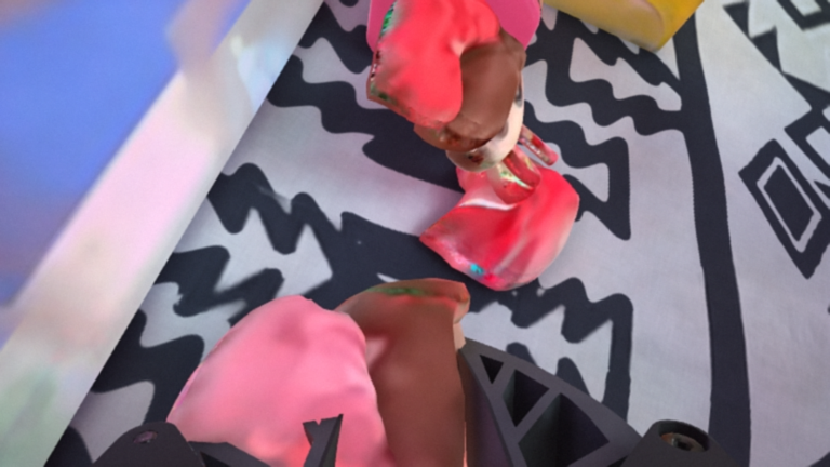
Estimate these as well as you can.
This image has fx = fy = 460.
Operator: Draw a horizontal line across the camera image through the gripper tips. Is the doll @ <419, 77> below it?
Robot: no
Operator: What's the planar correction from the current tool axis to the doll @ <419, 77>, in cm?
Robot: right by 0.0, up by 7.4
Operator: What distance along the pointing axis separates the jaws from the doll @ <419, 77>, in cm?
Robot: 2.5
